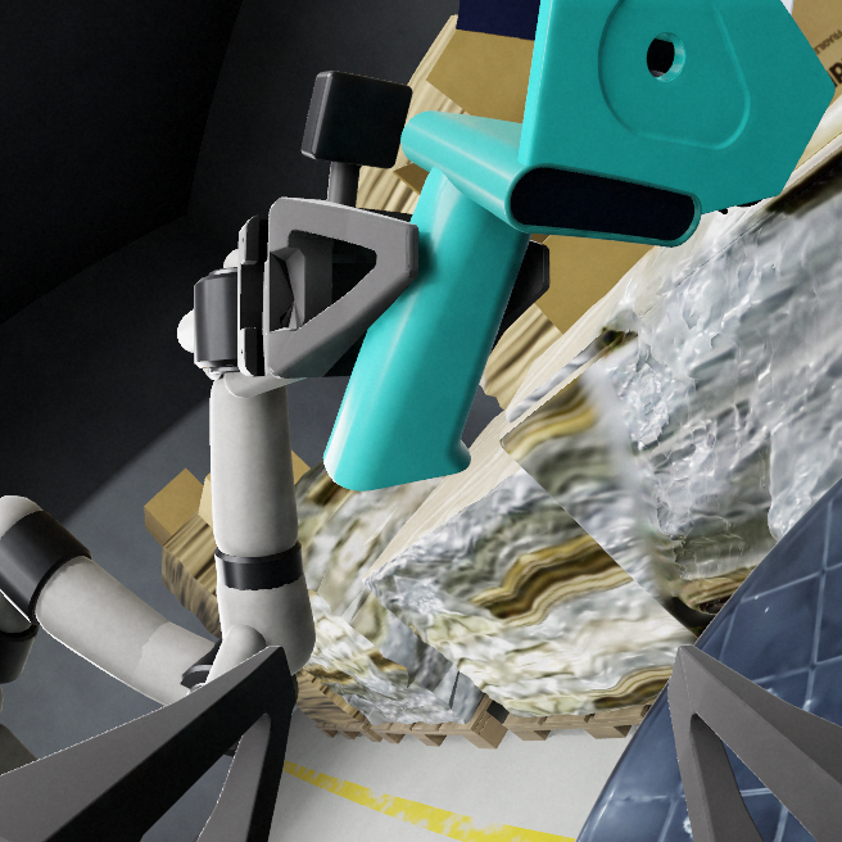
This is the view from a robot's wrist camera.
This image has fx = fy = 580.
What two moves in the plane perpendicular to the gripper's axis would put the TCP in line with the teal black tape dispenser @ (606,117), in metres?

Shift 0.029 metres to the right and 0.114 metres up.

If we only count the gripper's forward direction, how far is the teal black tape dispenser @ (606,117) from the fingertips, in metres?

Roughly 0.050 metres ahead of the tips.

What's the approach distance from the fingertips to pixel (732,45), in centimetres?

5.9 centimetres.

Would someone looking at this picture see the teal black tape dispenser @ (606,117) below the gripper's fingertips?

No.

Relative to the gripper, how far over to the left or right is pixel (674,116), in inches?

It's 1.9 inches to the right.

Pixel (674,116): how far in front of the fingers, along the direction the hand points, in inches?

Approx. 2.4 inches.

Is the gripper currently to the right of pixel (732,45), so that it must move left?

no

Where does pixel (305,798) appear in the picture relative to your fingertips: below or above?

In the picture, pixel (305,798) is below the fingertips.

